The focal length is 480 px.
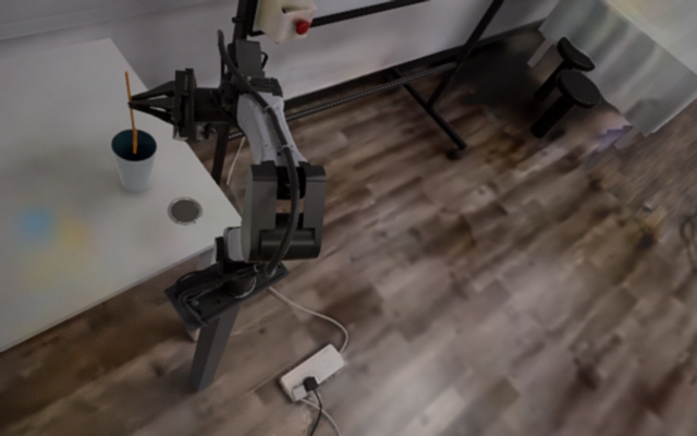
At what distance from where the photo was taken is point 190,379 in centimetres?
152.0

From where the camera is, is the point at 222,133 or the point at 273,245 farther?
the point at 222,133

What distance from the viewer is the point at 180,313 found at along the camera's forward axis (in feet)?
2.88

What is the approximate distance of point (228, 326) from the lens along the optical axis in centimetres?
110.4

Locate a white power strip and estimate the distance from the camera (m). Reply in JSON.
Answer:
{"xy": [325, 359], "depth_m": 1.683}

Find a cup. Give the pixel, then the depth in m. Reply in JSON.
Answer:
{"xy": [135, 165], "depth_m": 0.897}

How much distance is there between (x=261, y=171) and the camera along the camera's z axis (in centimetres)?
56.0

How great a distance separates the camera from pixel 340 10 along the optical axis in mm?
1393

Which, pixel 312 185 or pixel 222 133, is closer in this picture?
pixel 312 185

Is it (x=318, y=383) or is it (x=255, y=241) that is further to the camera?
(x=318, y=383)

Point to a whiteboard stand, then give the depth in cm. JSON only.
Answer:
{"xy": [481, 25], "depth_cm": 210.5}

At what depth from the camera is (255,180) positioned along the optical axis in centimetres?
55.4

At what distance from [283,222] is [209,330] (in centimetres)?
61.6

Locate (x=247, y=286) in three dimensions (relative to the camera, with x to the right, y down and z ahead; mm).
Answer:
(-188, 127, 903)

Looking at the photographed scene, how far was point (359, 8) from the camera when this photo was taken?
144.3cm

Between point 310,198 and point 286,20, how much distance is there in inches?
27.79

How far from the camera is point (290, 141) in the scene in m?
0.63

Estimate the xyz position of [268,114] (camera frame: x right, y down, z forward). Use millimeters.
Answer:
(-109, -140, 659)

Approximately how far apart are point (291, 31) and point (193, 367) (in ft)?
3.18

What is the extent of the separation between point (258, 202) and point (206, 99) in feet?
0.98
